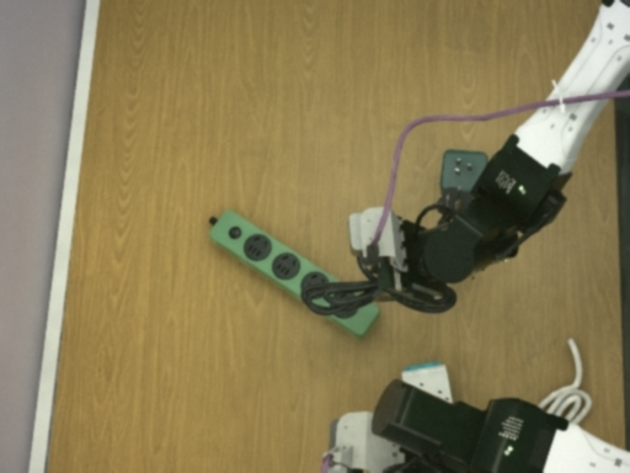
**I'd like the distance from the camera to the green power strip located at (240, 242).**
about 1.74 metres

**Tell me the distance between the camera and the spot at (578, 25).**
about 1.82 metres

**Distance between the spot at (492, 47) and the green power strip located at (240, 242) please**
about 0.43 metres

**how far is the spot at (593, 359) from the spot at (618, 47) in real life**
about 0.46 metres

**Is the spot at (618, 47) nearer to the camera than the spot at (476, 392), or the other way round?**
the spot at (618, 47)

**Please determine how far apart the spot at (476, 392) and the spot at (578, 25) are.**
about 0.52 metres

